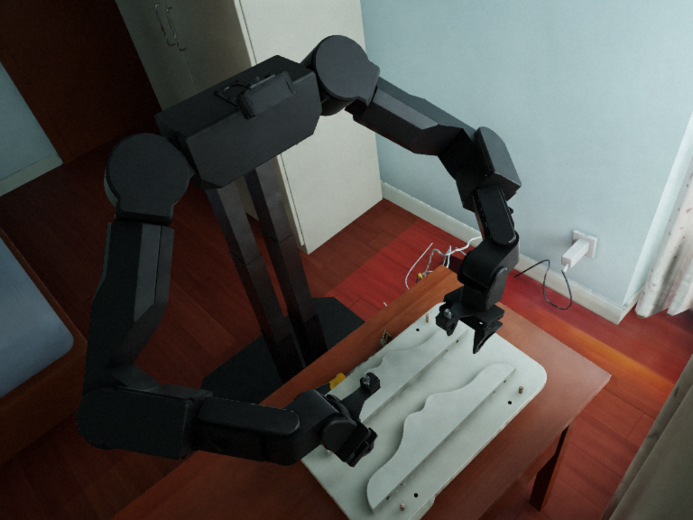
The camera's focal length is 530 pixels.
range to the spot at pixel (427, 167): 234 centimetres
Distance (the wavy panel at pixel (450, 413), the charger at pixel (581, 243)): 114 centimetres
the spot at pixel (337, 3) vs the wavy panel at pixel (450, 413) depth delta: 95 centimetres
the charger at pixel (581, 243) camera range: 188 centimetres
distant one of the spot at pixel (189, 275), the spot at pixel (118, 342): the spot at pixel (189, 275)
